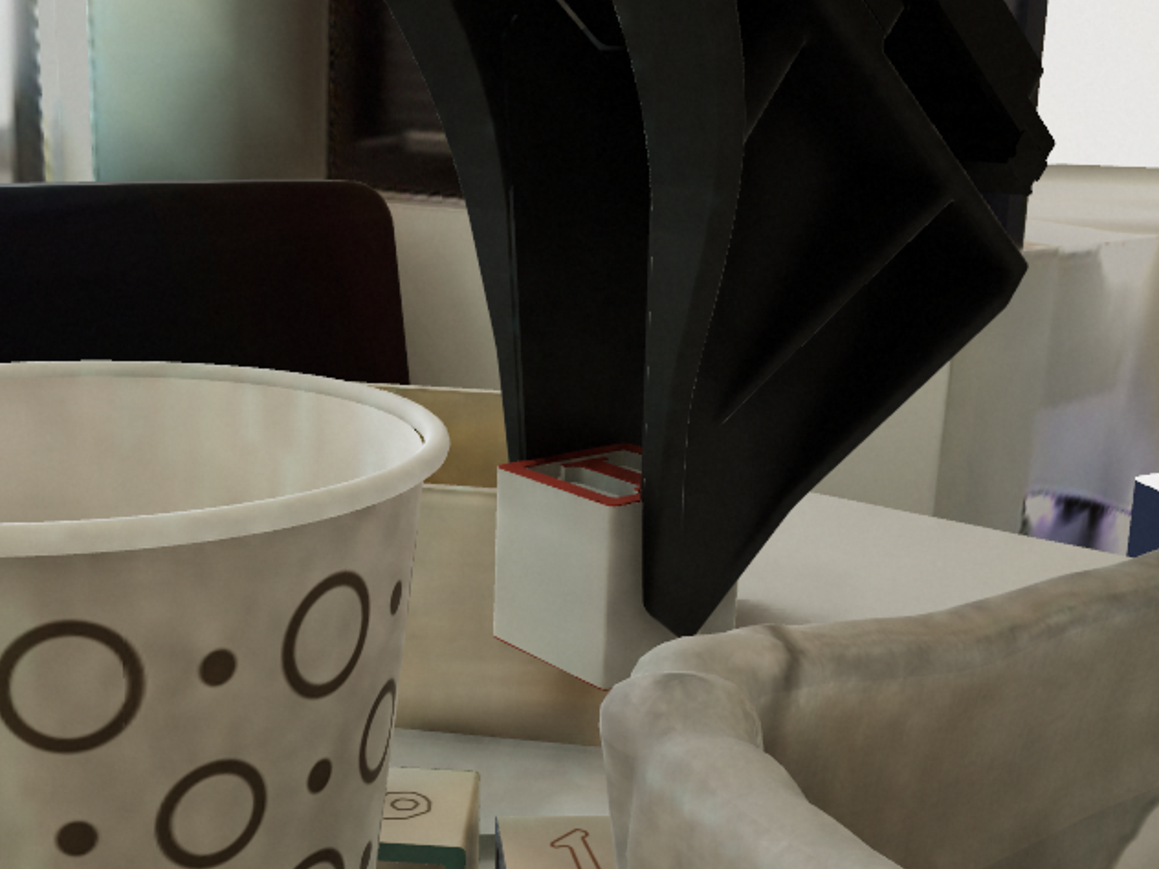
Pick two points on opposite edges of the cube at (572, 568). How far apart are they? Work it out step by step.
Physical size: about 4.1 cm
Edges: (552, 456), (593, 685)
Size in pixels = sqrt((593 - 552)^2 + (685 - 456)^2) = 233 px
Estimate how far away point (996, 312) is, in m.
0.237
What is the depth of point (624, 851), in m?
0.171
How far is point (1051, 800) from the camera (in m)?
0.218
